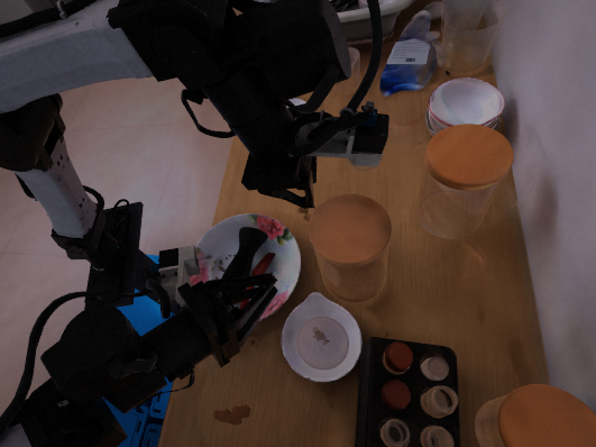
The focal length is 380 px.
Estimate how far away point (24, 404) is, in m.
0.344
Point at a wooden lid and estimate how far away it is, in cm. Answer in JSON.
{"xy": [354, 224], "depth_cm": 48.4}
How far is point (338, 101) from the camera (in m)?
0.816
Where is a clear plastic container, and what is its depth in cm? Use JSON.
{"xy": [461, 34], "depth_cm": 69.2}
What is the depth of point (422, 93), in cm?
76.6
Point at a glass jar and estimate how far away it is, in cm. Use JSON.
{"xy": [449, 203], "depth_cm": 52.3}
